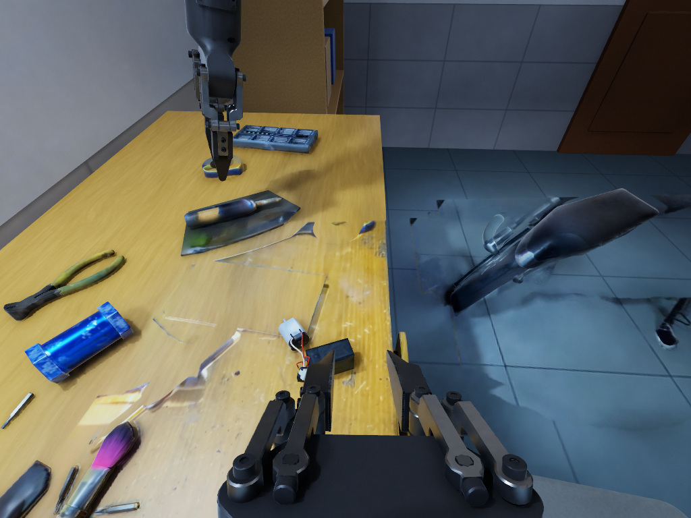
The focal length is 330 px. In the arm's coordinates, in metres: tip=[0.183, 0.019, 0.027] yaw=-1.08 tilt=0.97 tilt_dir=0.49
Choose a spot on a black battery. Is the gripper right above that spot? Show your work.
Black battery: at (342, 349)
Spot straight below the gripper: (356, 411)
Offset right in the picture ≈ -0.012 m
Offset up in the picture ≈ 0.043 m
Picture right, in the arm's axes = (cos(yaw), sin(yaw)) = (cos(-1.08), sin(-1.08)) = (0.471, -0.882)
Picture up, in the arm's axes = (-sin(yaw), cos(yaw)) = (0.882, 0.471)
Move = offset right * picture right + offset up * picture up = -0.012 * (0.471, -0.882) + 0.043 * (0.882, 0.471) = (0.032, 0.031) m
Goal = tip + move = (0.183, 0.019) + (0.032, 0.031) = (0.215, 0.050) m
Distance to move = sqrt(0.032^2 + 0.031^2) = 0.045 m
Lined up (within 0.02 m)? 0.045 >= 0.02, so no
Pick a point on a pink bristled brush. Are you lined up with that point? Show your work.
Pink bristled brush: at (118, 448)
Spot straight below the gripper: (356, 411)
Offset right in the picture ≈ -0.174 m
Offset up in the picture ≈ -0.031 m
Picture right, in the arm's axes = (cos(yaw), sin(yaw)) = (cos(-1.08), sin(-1.08)) = (0.471, -0.882)
Picture up, in the arm's axes = (-sin(yaw), cos(yaw)) = (0.882, 0.471)
Move = offset right * picture right + offset up * picture up = -0.174 * (0.471, -0.882) + (-0.031) * (0.882, 0.471) = (-0.109, 0.139) m
Goal = tip + move = (0.183, 0.019) + (-0.109, 0.139) = (0.074, 0.158) m
Distance to move = sqrt((-0.109)^2 + 0.139^2) = 0.177 m
Lined up (within 0.02 m)? 0.177 >= 0.02, so no
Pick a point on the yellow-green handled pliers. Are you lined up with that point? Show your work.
Yellow-green handled pliers: at (36, 299)
Spot straight below the gripper: (356, 411)
Offset right in the picture ≈ -0.328 m
Offset up in the picture ≈ 0.110 m
Picture right, in the arm's axes = (cos(yaw), sin(yaw)) = (cos(-1.08), sin(-1.08)) = (0.471, -0.882)
Picture up, in the arm's axes = (-sin(yaw), cos(yaw)) = (0.882, 0.471)
Move = offset right * picture right + offset up * picture up = -0.328 * (0.471, -0.882) + 0.110 * (0.882, 0.471) = (-0.057, 0.341) m
Goal = tip + move = (0.183, 0.019) + (-0.057, 0.341) = (0.126, 0.360) m
Distance to move = sqrt((-0.057)^2 + 0.341^2) = 0.346 m
Lined up (within 0.02 m)? 0.346 >= 0.02, so no
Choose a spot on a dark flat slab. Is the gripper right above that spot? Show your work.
Dark flat slab: at (264, 221)
Spot straight below the gripper: (356, 411)
Offset right in the picture ≈ -0.119 m
Offset up in the picture ≈ 0.251 m
Picture right, in the arm's axes = (cos(yaw), sin(yaw)) = (cos(-1.08), sin(-1.08)) = (0.471, -0.882)
Picture up, in the arm's axes = (-sin(yaw), cos(yaw)) = (0.882, 0.471)
Move = offset right * picture right + offset up * picture up = -0.119 * (0.471, -0.882) + 0.251 * (0.882, 0.471) = (0.165, 0.223) m
Goal = tip + move = (0.183, 0.019) + (0.165, 0.223) = (0.348, 0.242) m
Distance to move = sqrt(0.165^2 + 0.223^2) = 0.277 m
Lined up (within 0.02 m)? 0.277 >= 0.02, so no
